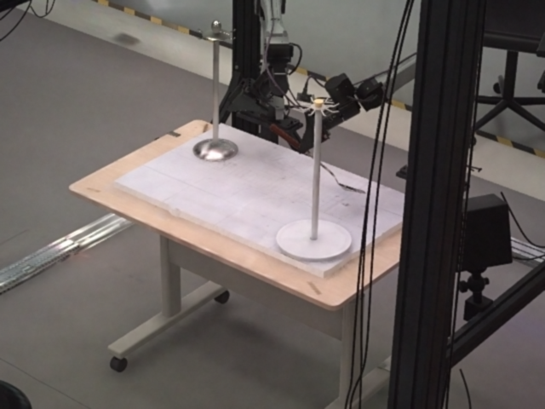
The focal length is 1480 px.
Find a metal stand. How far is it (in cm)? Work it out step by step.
Pixel: (217, 147)
Opposite edges: (215, 20), (215, 161)
Span in pixels = 161 - 20 = 141 px
Actual span ≈ 44.4 cm
Depth = focal length × actual span / span in pixels = 1480 × 44.4 / 141 = 466.0 cm
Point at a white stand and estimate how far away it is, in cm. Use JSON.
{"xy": [329, 241], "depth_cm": 409.8}
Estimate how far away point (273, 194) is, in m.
4.345
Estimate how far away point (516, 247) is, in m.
5.293
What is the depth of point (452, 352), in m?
2.998
